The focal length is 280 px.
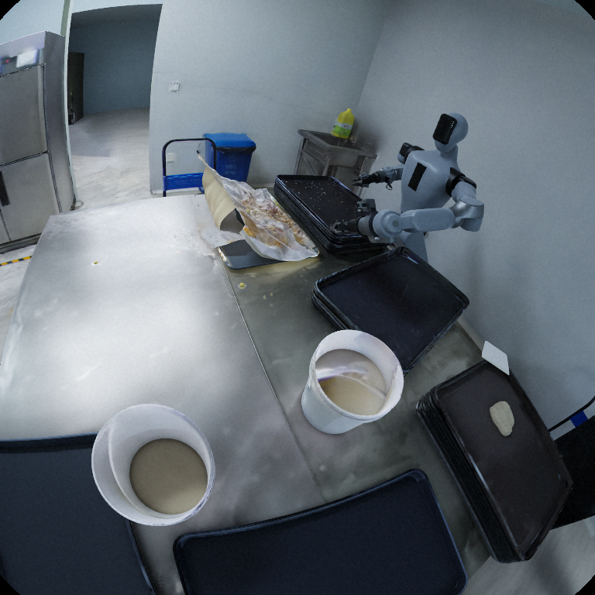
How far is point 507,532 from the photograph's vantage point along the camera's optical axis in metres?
0.367

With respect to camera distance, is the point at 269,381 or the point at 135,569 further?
the point at 269,381

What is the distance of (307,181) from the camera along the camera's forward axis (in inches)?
58.03

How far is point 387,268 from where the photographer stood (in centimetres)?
107.3

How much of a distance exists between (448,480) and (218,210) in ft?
3.922

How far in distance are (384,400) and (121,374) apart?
0.635m

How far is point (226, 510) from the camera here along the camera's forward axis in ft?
1.453

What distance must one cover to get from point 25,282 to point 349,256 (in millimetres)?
1304

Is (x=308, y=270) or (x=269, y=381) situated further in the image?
(x=308, y=270)

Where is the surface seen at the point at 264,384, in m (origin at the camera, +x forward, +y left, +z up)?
(0.679, 0.083, -0.219)

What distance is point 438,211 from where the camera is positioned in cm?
79.3

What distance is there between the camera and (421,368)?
825 mm

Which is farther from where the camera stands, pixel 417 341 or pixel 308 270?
pixel 308 270

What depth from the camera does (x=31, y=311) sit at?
606 millimetres

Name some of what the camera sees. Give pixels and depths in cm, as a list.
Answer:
- plain white bucket (165, 459): 45.5 cm
- black baking tray (498, 459): 53.0 cm

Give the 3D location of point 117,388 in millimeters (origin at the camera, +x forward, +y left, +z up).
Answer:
(561, 439, -222)

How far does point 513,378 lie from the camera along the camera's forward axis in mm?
725

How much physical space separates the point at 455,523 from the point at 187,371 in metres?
0.807
